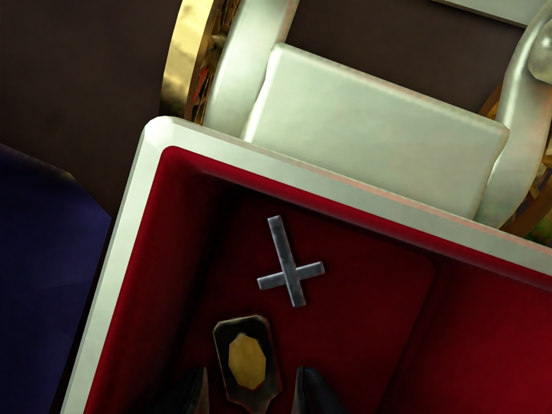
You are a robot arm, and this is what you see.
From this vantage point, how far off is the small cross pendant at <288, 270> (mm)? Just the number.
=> 90
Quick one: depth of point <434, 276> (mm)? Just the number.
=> 93
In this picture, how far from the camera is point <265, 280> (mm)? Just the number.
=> 91
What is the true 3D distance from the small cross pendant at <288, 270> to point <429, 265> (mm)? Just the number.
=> 30
